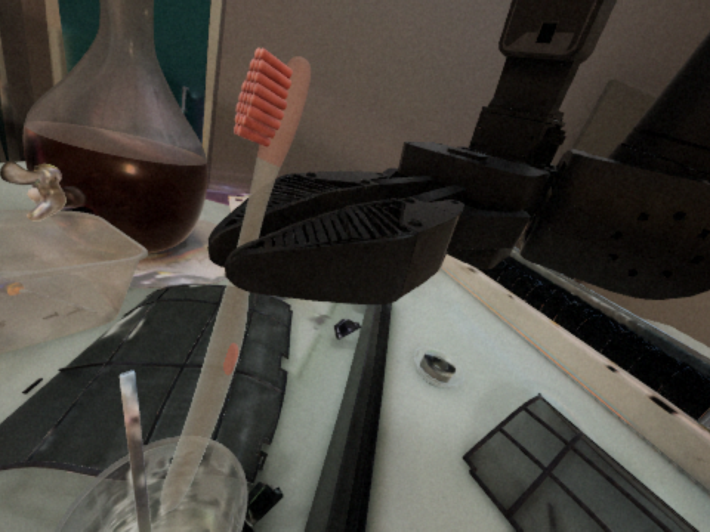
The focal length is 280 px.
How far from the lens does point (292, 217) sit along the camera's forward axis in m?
0.10

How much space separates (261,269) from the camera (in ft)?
0.26

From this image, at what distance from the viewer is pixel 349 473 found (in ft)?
0.80

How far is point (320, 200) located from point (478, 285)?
816mm

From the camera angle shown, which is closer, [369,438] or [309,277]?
[309,277]

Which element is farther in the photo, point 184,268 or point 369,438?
point 184,268

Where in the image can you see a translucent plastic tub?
[28, 302]

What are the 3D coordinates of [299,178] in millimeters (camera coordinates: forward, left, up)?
(121, 24, 38)

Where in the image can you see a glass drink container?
(79,139)

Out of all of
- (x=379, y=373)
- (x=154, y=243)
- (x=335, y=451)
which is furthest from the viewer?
(x=154, y=243)

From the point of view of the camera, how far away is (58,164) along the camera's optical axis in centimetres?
39.1

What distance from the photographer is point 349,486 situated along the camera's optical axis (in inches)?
9.32

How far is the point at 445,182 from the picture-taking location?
0.16 meters

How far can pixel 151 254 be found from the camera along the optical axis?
0.53 meters

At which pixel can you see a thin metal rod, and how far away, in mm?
[127, 399], 121 mm

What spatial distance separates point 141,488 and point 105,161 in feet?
1.46

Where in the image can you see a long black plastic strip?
(335, 495)

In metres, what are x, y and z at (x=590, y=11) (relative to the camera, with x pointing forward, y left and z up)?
(0.139, -0.120, 0.130)

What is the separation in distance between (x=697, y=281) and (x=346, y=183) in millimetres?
211

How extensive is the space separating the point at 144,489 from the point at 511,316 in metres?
0.76

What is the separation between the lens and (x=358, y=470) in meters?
0.26
